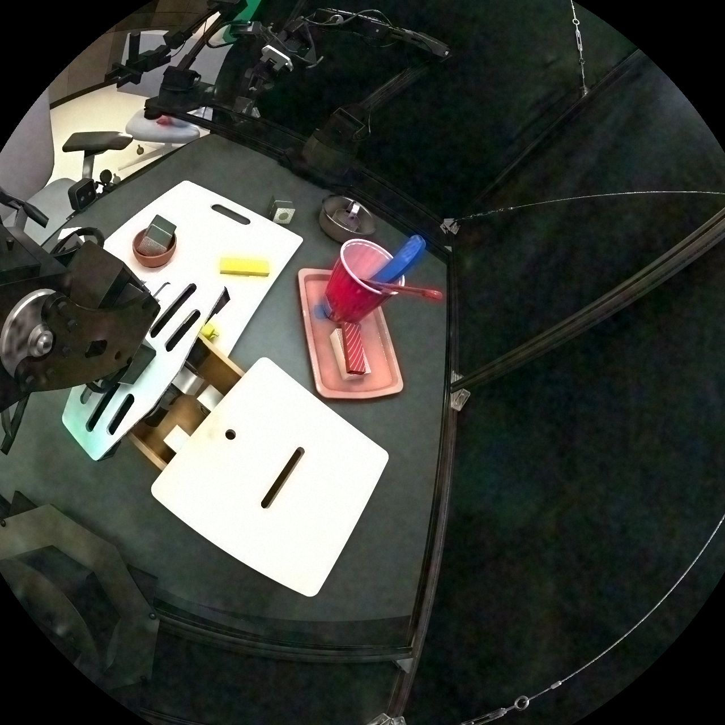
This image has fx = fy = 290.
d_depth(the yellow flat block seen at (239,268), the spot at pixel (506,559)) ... 0.116 m
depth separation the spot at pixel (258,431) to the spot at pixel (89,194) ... 0.050 m
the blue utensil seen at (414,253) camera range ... 0.370 m
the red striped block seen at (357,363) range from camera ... 0.386 m
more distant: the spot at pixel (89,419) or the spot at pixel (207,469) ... the spot at pixel (207,469)
